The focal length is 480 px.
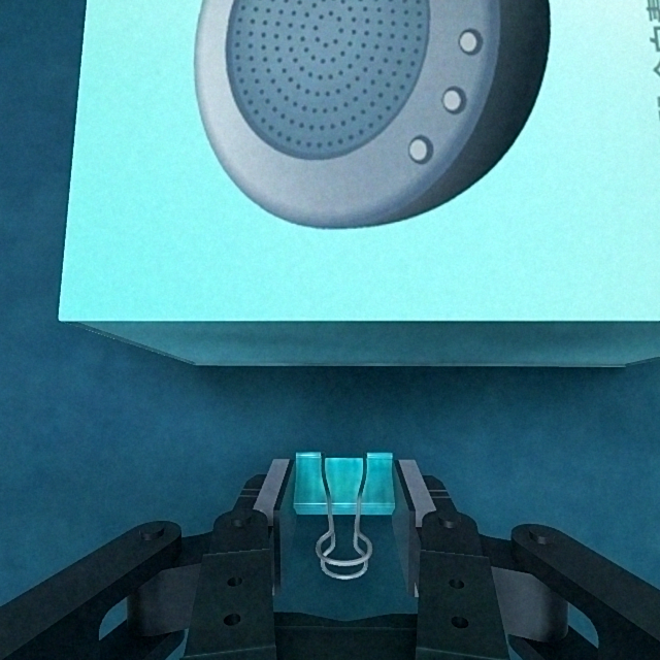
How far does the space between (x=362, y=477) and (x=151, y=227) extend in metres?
0.10

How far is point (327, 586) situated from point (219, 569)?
10.5 centimetres

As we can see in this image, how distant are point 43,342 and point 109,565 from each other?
0.13 metres

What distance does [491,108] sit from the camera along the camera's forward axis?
4.25 inches

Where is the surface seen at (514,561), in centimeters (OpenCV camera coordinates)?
(3.9, 4.9, 10.1)

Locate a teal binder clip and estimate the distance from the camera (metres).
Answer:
(319, 497), 0.146 metres

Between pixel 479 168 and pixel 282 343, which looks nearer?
pixel 479 168

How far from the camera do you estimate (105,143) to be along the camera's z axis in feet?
0.36

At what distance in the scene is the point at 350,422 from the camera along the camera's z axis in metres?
0.18

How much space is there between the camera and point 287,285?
10.3 cm

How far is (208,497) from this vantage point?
179mm

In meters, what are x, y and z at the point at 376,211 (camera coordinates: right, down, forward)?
(0.010, -0.026, 0.105)

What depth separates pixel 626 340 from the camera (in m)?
0.13

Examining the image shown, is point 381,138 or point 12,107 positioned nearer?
point 381,138

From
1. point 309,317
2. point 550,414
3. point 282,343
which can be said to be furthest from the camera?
point 550,414

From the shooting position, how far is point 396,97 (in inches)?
4.30

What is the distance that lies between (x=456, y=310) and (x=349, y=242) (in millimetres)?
27

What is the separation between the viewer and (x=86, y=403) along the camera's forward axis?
0.611 feet
